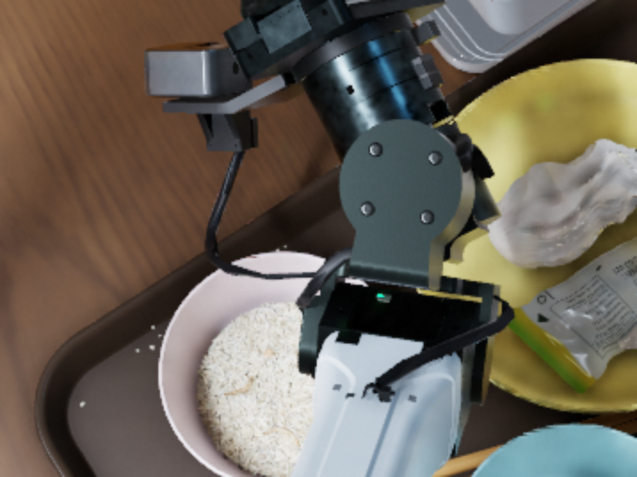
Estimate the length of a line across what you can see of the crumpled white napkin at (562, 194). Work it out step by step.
Real size ~ 4.8 cm
Endpoints: (537, 163), (597, 238)
Size in the image = sqrt((597 - 537)**2 + (238 - 163)**2) = 96 px
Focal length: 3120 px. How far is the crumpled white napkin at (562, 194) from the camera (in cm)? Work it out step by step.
Depth = focal length * real size / size in the image = 3120 * 4.8 / 96 = 156.0 cm
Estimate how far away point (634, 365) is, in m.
1.52
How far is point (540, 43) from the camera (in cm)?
158.9
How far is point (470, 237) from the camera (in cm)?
143.7
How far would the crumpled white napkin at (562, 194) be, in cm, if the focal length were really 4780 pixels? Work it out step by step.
Depth = focal length * real size / size in the image = 4780 * 4.8 / 96 = 239.0 cm
